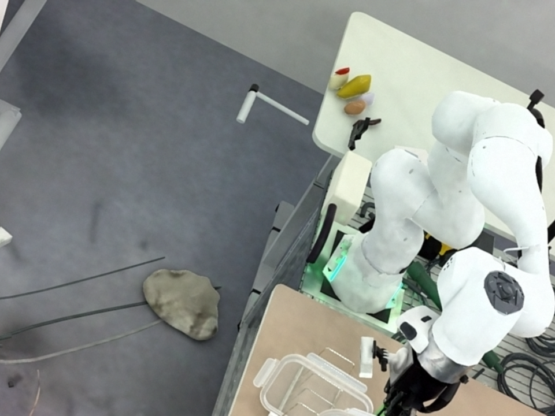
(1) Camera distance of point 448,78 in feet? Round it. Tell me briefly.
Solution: The camera is 10 feet from point 448,78.
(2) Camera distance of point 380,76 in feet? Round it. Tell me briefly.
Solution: The camera is 10 feet from point 380,76.
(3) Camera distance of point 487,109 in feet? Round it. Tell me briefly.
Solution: The camera is 6 feet from point 487,109.
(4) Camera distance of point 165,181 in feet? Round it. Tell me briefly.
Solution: The camera is 12 feet from point 165,181.
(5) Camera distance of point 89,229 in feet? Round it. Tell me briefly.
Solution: The camera is 11 feet from point 89,229.
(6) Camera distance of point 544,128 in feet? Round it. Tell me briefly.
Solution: The camera is 7 feet from point 544,128.
